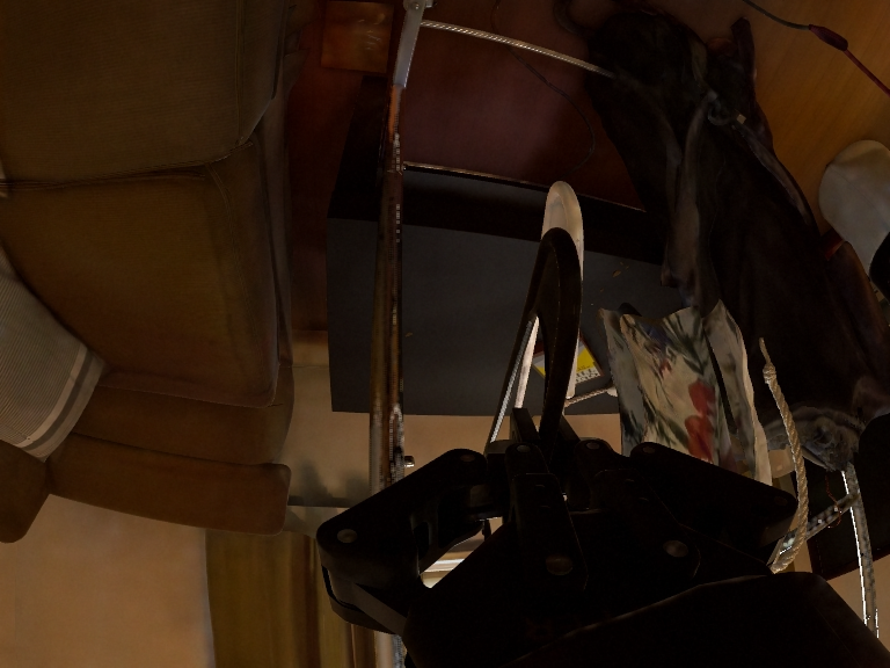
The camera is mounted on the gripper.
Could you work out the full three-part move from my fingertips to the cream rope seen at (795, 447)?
Right 34.6 centimeters, down 11.0 centimeters and forward 13.8 centimeters
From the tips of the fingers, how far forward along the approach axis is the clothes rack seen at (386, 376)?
12.0 centimeters
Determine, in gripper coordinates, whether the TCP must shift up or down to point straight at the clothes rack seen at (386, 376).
Down
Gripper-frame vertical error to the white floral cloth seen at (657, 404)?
Down 6.0 centimeters
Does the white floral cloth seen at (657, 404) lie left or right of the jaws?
Right
